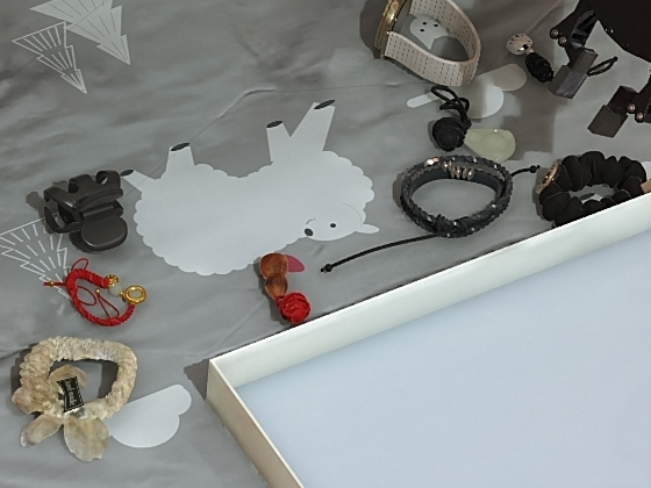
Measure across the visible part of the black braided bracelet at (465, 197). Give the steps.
Real size ≈ 6.8 cm
Edge pixels: (401, 189), (507, 203)
Size in the image = √((507 - 401)² + (203 - 189)²) = 107 px
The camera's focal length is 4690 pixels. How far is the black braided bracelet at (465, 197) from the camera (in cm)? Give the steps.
Distance = focal length × real size / size in the image = 4690 × 6.8 / 107 = 298.1 cm
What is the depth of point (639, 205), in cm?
292.4
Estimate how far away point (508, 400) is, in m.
2.843
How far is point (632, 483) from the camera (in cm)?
279.6
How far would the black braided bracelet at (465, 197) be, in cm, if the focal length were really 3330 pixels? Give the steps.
Distance = focal length × real size / size in the image = 3330 × 6.8 / 107 = 211.6 cm
